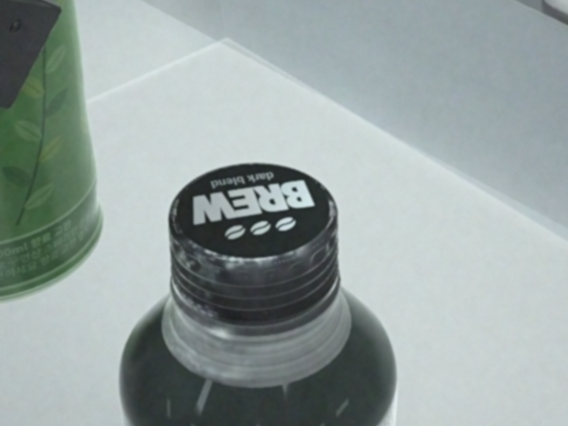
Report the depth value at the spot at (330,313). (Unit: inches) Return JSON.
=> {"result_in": 11.1}
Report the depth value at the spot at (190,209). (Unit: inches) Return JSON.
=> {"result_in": 10.8}
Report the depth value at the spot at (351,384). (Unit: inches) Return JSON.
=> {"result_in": 11.2}
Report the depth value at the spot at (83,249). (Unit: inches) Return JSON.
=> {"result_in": 13.5}
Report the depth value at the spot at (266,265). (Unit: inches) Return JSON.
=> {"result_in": 10.2}
